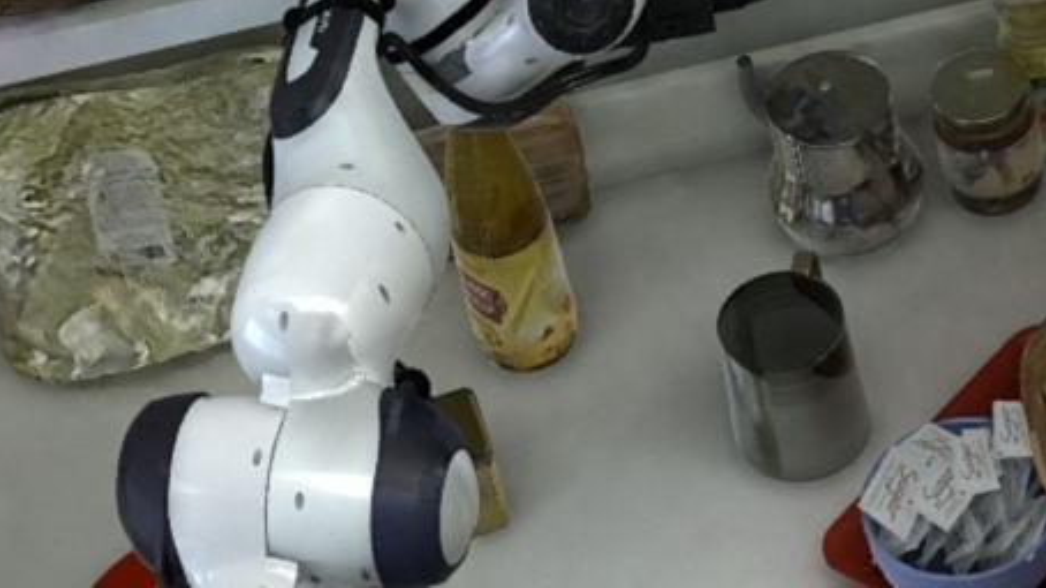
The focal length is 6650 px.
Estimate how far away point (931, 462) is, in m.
4.673
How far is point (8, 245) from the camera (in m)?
4.922
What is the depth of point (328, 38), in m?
4.088
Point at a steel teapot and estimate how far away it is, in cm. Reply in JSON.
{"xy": [830, 130], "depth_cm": 486.1}
